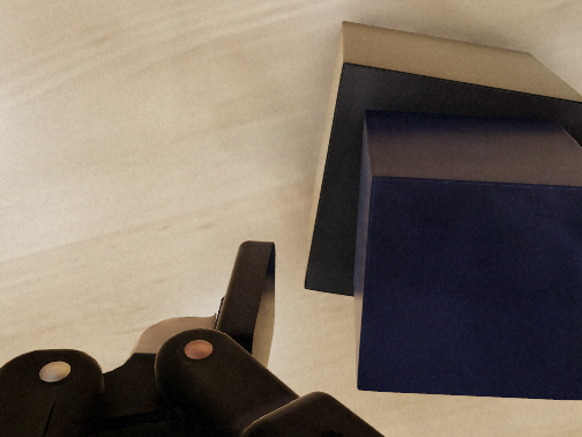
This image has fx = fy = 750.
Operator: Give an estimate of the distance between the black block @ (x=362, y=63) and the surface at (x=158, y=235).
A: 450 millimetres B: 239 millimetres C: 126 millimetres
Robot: C
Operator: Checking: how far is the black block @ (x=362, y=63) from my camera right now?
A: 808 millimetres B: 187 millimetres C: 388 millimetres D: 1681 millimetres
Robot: B
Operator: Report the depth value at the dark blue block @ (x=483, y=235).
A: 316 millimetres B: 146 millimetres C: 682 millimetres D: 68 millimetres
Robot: B
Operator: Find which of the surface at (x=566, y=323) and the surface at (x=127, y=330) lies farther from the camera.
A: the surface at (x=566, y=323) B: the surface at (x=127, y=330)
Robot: B
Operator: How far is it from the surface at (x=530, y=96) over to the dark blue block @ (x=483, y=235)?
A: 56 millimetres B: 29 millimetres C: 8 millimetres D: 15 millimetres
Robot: A
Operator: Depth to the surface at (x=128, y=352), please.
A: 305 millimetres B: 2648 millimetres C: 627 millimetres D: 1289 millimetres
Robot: A
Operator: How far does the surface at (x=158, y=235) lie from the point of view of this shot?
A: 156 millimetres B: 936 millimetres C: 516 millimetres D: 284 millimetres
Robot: D
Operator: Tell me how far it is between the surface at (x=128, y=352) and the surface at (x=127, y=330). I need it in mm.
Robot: 10 millimetres
